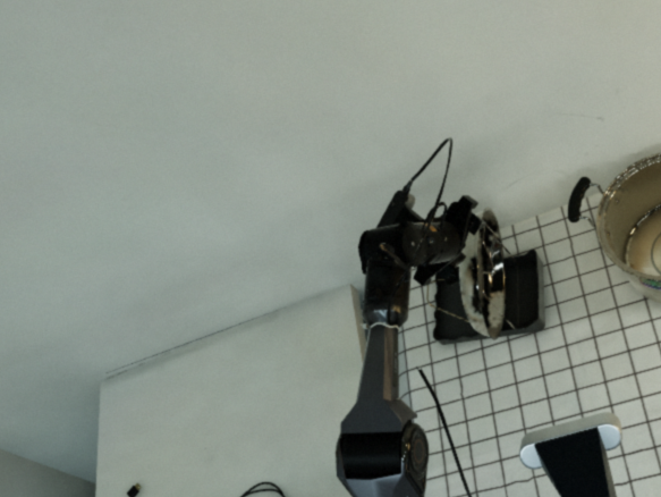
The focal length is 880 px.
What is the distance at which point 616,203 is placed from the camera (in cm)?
137.2

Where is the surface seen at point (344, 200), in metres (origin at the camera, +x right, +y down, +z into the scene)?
(0.024, -0.081, 1.483)

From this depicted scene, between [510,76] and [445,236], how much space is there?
0.894 ft

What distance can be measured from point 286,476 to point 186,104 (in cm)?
68.3

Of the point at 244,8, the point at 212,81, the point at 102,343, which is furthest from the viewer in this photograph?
the point at 102,343

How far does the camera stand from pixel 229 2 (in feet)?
3.70

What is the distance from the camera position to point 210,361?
1.79 meters

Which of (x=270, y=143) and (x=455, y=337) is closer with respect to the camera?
(x=270, y=143)

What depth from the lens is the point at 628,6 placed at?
45.82 inches

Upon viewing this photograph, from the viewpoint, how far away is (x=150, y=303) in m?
1.71

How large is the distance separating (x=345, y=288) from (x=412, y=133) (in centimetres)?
44.2

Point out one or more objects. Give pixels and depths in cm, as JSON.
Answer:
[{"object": "black rack", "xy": [530, 304], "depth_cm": 147.5}]

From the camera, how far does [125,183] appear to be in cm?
140.9

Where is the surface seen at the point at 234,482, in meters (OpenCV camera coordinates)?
(-0.170, 0.419, 1.621)

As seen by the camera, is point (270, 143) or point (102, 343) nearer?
point (270, 143)

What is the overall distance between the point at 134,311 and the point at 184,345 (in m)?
0.17

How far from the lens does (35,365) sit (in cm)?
186.9

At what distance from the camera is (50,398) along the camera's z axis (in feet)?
6.55
